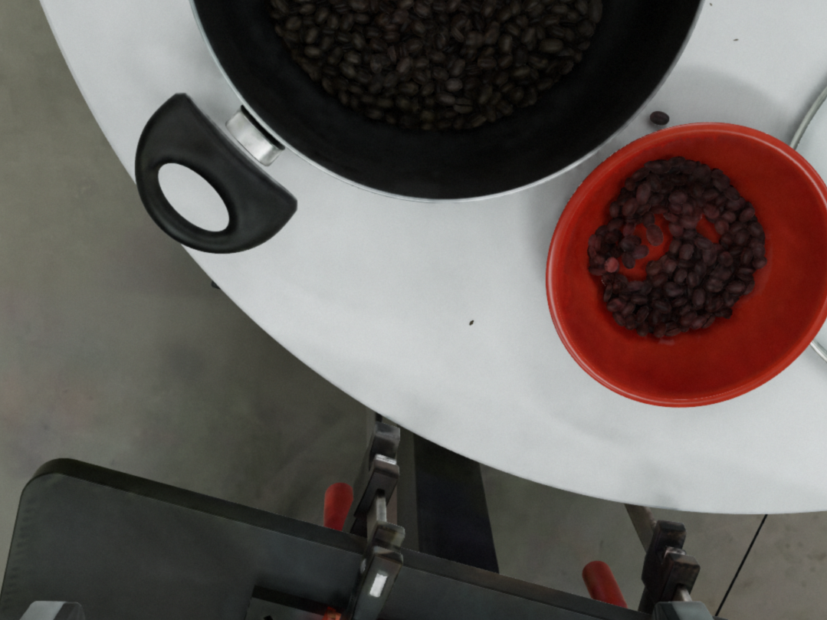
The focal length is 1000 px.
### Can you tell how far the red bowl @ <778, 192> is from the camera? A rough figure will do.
0.57 meters

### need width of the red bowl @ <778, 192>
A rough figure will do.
0.16 meters

